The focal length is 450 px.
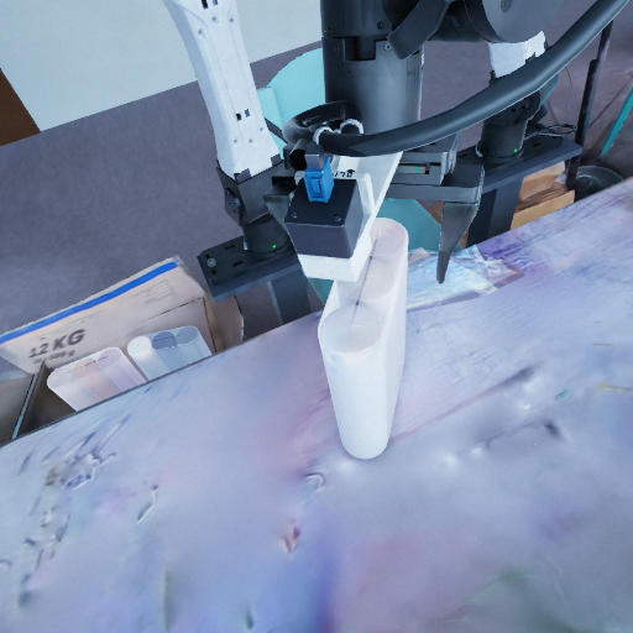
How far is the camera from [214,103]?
0.472 m

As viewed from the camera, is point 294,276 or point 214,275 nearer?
point 214,275

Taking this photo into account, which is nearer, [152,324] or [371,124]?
[371,124]

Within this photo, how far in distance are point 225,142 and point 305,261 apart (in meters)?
0.331

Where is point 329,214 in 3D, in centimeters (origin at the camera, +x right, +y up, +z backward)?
(0.6, 4.6, -20.5)

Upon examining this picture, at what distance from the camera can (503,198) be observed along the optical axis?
76.5 cm

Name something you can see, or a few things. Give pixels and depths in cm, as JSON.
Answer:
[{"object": "tall pack", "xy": [357, 370], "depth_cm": 33.3}]

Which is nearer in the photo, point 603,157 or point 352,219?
point 352,219

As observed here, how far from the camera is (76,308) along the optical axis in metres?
0.896

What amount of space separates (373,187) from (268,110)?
86.5 cm

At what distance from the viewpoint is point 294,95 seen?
1.034m

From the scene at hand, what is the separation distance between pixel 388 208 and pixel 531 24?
41.90 inches

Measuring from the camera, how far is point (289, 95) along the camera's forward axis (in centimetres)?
102.8

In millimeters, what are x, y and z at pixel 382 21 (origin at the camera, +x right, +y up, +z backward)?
(33, 148, -227)

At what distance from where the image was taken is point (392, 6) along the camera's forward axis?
0.203 m

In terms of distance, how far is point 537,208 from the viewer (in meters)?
1.256

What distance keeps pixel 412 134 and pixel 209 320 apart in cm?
77.2

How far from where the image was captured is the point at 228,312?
0.832m
